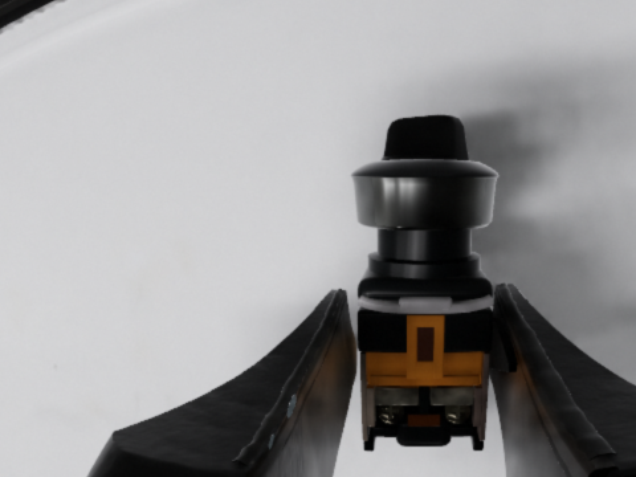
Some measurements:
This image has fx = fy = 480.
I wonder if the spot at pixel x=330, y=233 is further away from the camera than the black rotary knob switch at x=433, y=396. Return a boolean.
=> True
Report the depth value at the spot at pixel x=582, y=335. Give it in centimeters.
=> 13.9cm.
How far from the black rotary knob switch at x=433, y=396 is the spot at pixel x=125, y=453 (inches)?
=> 2.7in.
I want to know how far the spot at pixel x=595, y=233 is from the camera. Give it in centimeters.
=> 13.5cm.
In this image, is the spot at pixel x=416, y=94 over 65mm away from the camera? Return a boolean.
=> True
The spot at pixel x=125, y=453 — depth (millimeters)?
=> 48mm.
